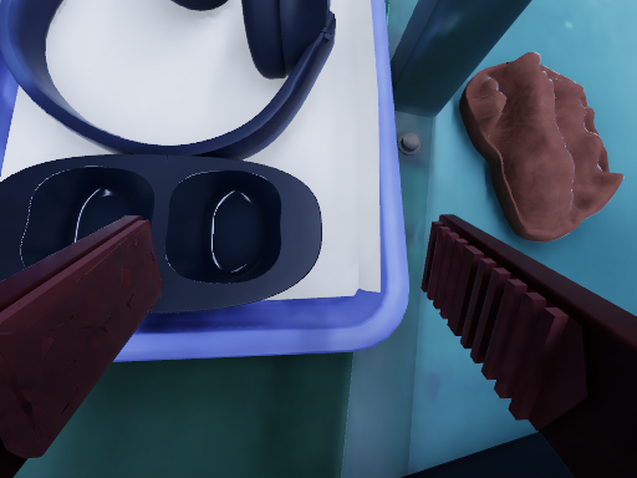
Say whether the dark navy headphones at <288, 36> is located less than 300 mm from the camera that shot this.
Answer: Yes.
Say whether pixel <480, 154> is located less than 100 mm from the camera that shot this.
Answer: No.
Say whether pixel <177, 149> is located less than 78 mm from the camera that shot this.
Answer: No.
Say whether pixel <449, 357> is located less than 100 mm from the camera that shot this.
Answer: No.
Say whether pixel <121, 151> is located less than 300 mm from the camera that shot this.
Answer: Yes.
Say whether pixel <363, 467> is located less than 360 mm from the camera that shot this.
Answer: Yes.
